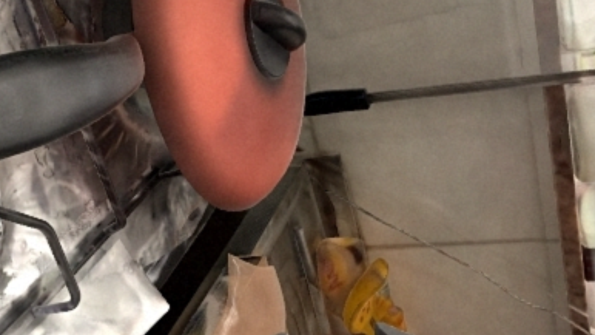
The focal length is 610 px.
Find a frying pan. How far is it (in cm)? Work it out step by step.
Location: (30, 118)
Edges: (25, 49), (54, 141)
Apparent size = sqrt((54 - 25)**2 + (141 - 49)**2) = 96 px
Physical size ~ 2.8 cm
Distance = focal length * physical size / apparent size = 610 * 2.8 / 96 = 17.8 cm
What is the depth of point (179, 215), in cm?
43.7
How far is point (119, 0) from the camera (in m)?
0.393
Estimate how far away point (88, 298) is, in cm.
33.6
